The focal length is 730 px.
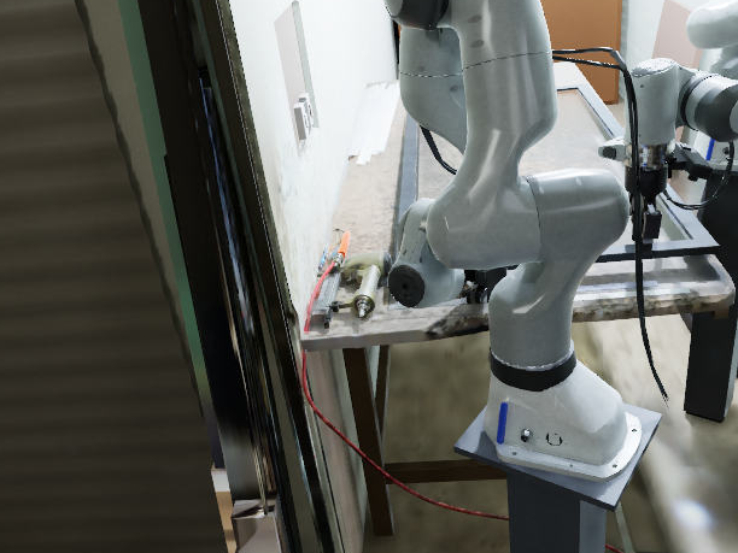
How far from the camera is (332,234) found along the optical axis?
1766 mm

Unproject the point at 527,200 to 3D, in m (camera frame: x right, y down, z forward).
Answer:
(0.190, -0.091, 0.872)

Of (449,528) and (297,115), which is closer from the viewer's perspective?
(297,115)

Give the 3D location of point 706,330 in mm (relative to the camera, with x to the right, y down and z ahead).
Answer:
(946, 152, 2043)

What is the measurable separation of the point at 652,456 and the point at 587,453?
125.5cm

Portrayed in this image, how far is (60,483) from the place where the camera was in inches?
70.94

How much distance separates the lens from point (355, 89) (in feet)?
8.316

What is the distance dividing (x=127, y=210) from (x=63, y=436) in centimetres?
64.5

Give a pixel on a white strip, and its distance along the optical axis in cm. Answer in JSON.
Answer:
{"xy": [386, 130], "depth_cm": 239.0}

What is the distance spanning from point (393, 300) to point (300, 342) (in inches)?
8.25

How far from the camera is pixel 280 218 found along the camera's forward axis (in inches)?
50.99

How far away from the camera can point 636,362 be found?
2.464 meters

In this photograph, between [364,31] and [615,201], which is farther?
[364,31]

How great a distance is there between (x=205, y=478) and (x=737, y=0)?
64.52 inches

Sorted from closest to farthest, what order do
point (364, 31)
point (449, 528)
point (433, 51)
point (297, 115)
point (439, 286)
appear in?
point (433, 51)
point (439, 286)
point (297, 115)
point (449, 528)
point (364, 31)

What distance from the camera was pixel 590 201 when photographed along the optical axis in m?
0.873

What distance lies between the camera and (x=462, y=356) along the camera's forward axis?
2.618 m

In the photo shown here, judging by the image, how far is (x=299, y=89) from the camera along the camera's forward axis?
1.635 metres
